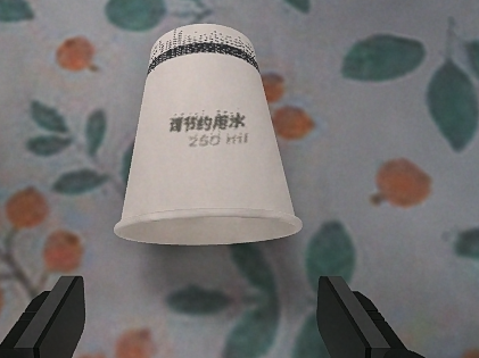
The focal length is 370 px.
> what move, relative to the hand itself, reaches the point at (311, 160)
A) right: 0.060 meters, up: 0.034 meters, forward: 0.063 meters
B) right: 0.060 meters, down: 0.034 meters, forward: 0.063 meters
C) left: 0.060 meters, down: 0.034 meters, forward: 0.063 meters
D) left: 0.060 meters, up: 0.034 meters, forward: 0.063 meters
A
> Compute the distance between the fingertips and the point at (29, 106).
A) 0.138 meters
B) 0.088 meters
A
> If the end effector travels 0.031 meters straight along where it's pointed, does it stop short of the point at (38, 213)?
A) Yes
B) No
A
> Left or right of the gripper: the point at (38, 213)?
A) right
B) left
B
